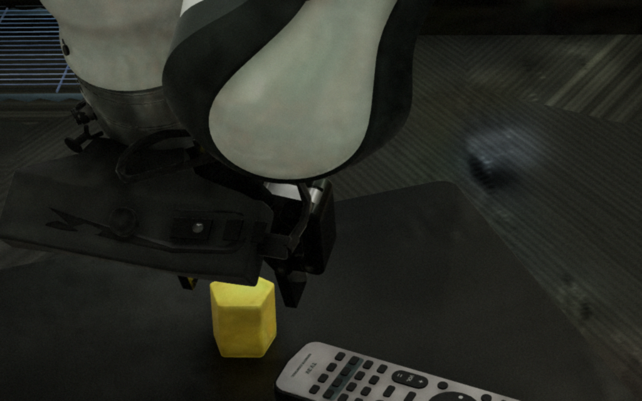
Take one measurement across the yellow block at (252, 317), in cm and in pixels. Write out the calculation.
Actual size ≈ 3.9 cm
Endpoints: (212, 321), (275, 316)
Size in the image = sqrt((275 - 212)^2 + (321 - 316)^2) = 63 px
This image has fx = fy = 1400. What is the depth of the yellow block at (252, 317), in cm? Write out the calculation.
Depth = focal length * actual size / size in the image = 1400 * 3.9 / 63 = 86.7 cm
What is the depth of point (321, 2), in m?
0.514
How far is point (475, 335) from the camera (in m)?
0.882
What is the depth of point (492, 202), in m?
2.611
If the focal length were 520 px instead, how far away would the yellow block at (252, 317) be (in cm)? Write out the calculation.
Depth = focal length * actual size / size in the image = 520 * 3.9 / 63 = 32.2 cm
